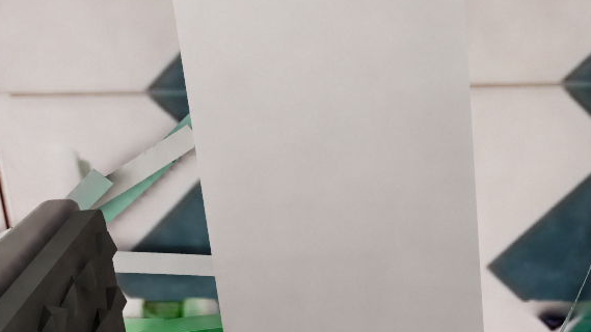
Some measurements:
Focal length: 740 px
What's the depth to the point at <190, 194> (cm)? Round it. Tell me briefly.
It's roughly 58 cm from the lens.

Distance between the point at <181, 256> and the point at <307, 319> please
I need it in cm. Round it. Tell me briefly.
Just about 54 cm.

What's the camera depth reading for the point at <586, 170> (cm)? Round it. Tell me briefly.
Close to 56 cm.

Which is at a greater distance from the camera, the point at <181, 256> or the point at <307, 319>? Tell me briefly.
Probably the point at <181, 256>.

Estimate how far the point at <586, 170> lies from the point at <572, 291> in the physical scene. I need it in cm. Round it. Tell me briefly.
Somewhere around 11 cm.

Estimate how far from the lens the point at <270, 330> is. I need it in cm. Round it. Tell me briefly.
Depth: 5 cm.

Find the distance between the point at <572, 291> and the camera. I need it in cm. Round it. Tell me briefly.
Roughly 59 cm.

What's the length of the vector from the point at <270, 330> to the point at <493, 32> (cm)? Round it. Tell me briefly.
Around 51 cm, point to point.

